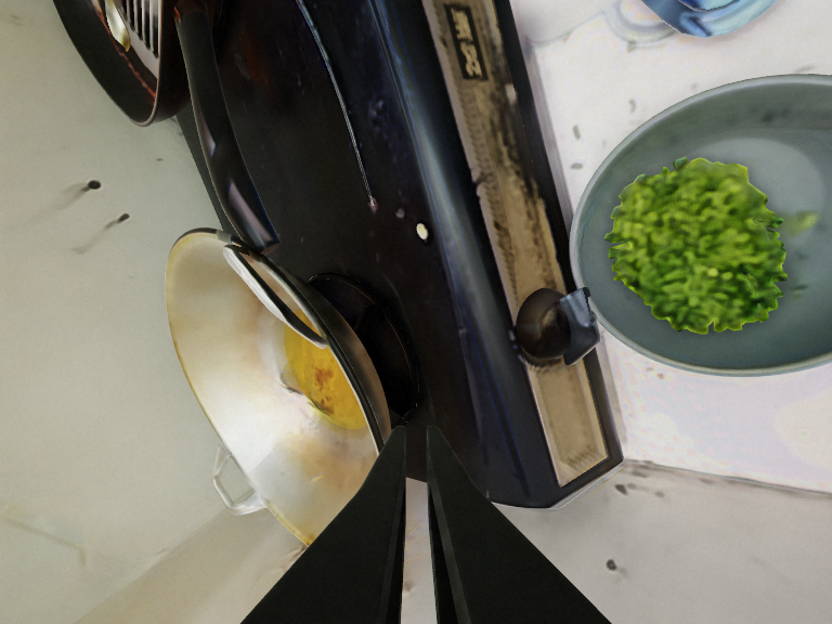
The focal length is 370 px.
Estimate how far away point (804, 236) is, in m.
0.232
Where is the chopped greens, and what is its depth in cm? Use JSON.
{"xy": [724, 242], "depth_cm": 24.1}
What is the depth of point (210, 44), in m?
0.244
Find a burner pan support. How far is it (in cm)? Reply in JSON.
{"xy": [393, 401], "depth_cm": 34.4}
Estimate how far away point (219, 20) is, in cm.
32.2
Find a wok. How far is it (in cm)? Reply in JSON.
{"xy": [258, 324], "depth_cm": 38.4}
